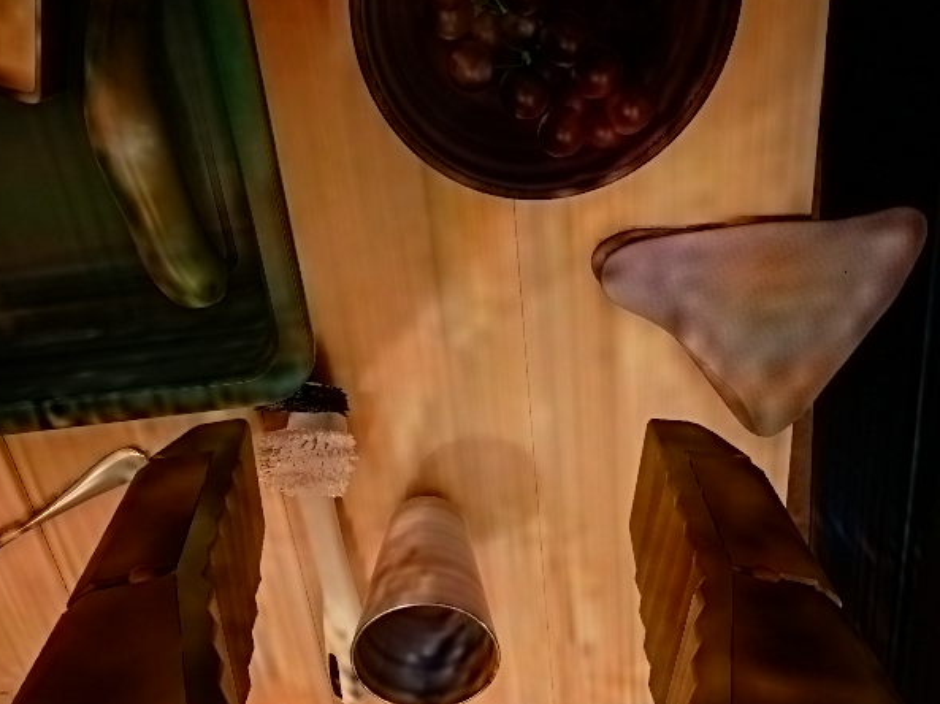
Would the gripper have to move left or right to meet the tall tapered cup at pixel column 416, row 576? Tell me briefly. I'd say left.
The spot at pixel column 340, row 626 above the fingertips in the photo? No.
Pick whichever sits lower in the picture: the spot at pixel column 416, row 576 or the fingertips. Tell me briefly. In the picture, the spot at pixel column 416, row 576 appears lower than the fingertips.
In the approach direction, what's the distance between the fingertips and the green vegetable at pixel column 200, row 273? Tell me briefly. About 9.5 inches, forward only.
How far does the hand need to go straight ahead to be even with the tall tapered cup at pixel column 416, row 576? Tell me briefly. About 6.9 inches, forward only.
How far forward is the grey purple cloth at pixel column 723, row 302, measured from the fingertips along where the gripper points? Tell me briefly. Still 10.4 inches.
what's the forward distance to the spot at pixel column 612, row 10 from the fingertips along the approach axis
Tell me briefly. Something like 10.7 inches.
